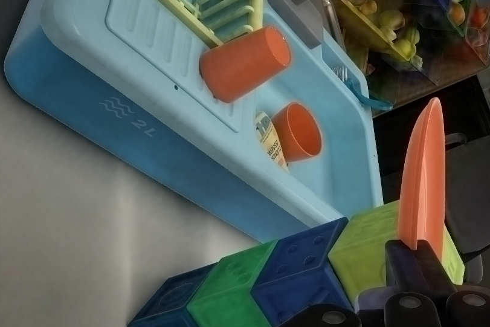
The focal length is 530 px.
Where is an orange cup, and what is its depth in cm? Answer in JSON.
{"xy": [258, 57], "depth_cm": 34.8}
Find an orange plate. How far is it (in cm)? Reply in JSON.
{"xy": [430, 187], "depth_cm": 23.7}
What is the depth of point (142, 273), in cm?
38.4
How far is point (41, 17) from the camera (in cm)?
28.5
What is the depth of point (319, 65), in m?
0.56
